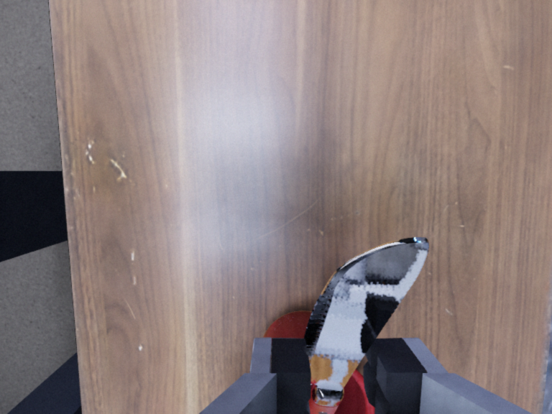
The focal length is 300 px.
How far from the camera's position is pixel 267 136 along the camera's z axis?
0.271 meters

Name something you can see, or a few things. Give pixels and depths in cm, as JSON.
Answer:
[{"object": "knife", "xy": [376, 269], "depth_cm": 5.1}]

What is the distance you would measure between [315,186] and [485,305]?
198mm

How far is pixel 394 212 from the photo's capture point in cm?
27.7

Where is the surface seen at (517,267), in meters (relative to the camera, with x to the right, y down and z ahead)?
(0.226, 0.056, 0.281)

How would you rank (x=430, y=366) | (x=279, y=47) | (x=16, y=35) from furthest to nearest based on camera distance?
1. (x=16, y=35)
2. (x=279, y=47)
3. (x=430, y=366)

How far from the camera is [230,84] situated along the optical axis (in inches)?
10.47

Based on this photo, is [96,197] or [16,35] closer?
[96,197]

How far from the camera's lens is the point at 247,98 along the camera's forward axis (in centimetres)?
26.7

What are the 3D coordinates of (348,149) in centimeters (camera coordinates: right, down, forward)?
(6.6, -5.2, 27.1)

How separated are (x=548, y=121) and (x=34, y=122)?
4.792 feet

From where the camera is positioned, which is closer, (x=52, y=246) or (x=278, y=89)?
(x=278, y=89)

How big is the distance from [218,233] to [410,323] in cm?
20.3

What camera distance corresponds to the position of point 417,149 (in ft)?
0.886

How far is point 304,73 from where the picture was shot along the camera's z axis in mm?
264

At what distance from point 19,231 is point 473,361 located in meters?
0.661

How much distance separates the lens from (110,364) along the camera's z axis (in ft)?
0.982

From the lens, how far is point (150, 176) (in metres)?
0.277
